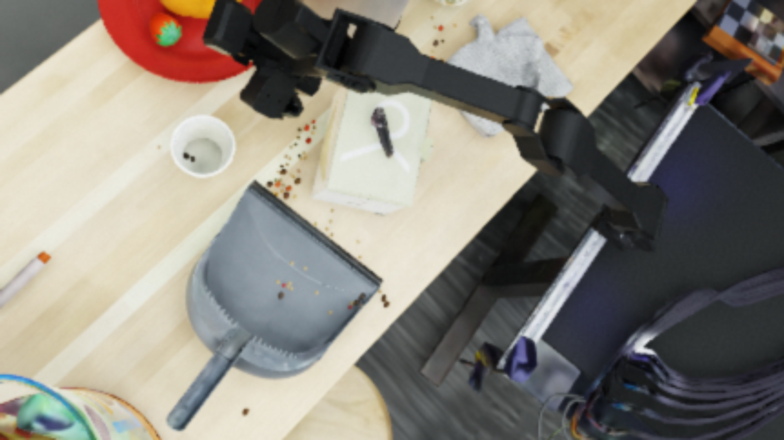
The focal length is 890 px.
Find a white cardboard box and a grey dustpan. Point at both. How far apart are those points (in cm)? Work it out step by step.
White cardboard box: at (350, 180), depth ~ 114.0 cm
Grey dustpan: at (224, 295), depth ~ 120.8 cm
Difference across the image ~ 24.1 cm
Depth difference = 120.8 - 114.0 = 6.8 cm
Straight-line distance = sqrt(difference across the image**2 + depth difference**2) = sqrt(24.1**2 + 6.8**2) = 25.0 cm
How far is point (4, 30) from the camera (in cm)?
212.3
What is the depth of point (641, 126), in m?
2.561
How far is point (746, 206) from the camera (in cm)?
151.4
